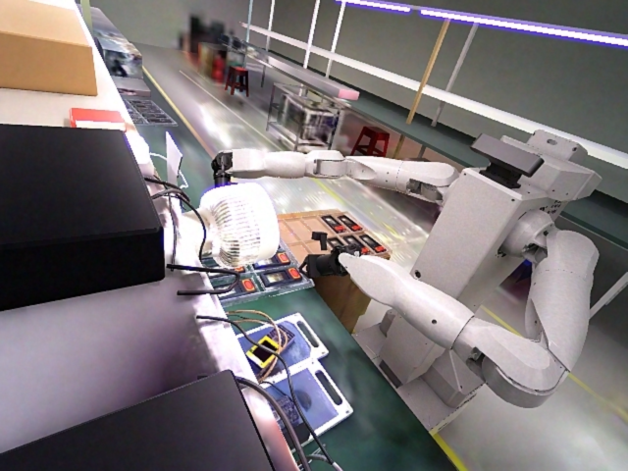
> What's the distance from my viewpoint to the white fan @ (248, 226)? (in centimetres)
roughly 54.0 cm
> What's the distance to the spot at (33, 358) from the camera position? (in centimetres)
roughly 24.2 cm
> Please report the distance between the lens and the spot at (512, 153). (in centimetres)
roughly 79.0 cm
